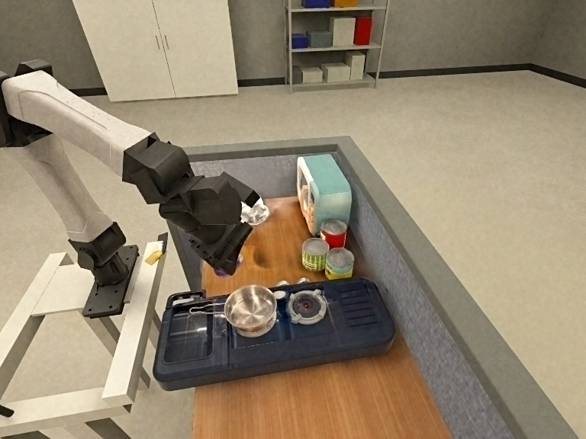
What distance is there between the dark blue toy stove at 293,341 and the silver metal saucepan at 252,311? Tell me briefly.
The distance is about 98 mm.
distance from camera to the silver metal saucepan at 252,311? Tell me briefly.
Roughly 590 mm from the viewpoint.
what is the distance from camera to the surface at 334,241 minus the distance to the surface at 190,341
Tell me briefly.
About 152 mm further away.
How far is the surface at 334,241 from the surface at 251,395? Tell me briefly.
Somewhere around 367 mm.
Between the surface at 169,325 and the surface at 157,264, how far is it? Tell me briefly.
I get 225 mm.
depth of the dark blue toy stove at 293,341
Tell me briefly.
549 mm from the camera.
